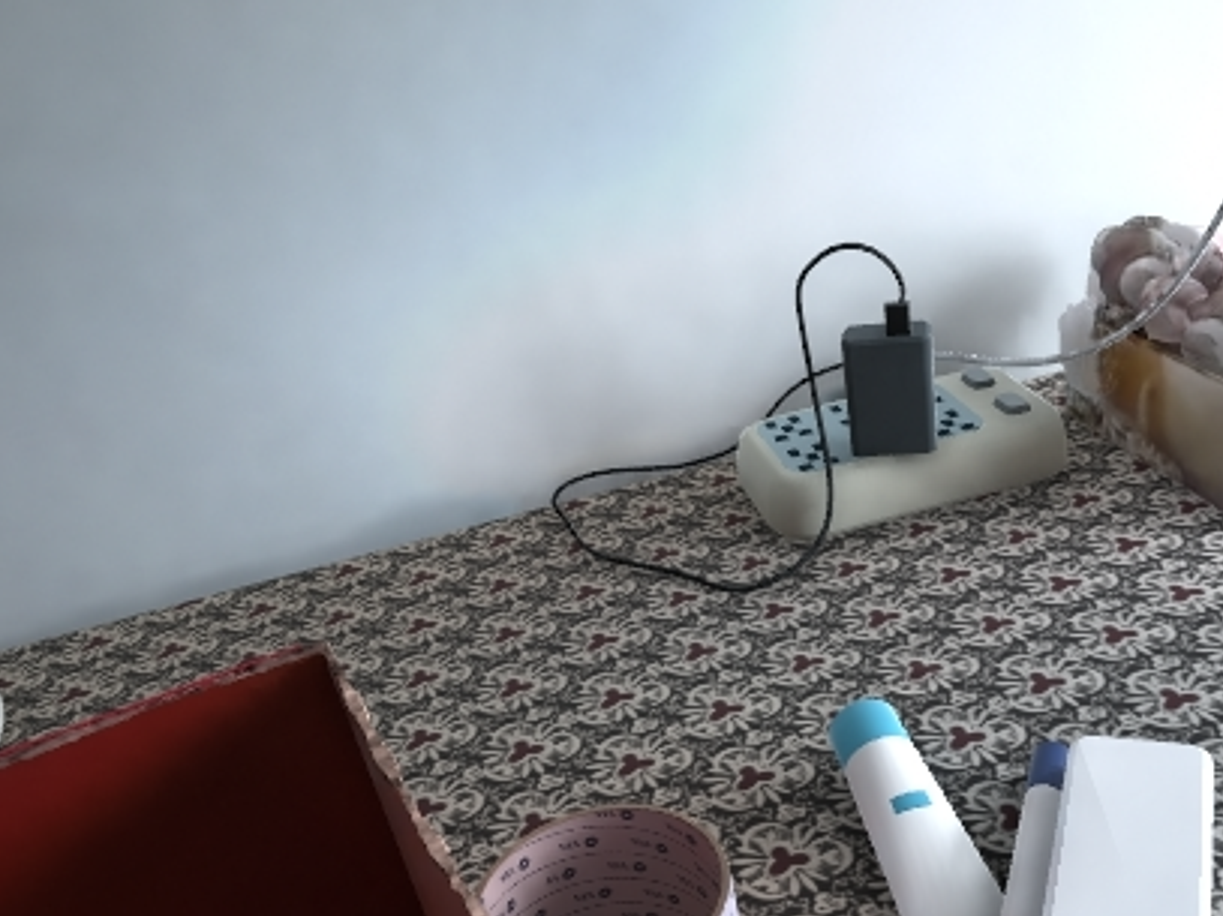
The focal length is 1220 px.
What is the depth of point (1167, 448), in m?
0.64
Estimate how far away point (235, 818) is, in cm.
38.4
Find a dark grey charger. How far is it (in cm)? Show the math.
Pixel: (884, 424)
Edge pixels: (883, 306), (895, 453)
Apparent size = √((895 − 883)² + (453 − 306)²) = 147 px
True size ≈ 7.6 cm
Distance = focal length × true size / apparent size = 1220 × 7.6 / 147 = 63.1 cm
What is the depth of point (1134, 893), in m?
0.37
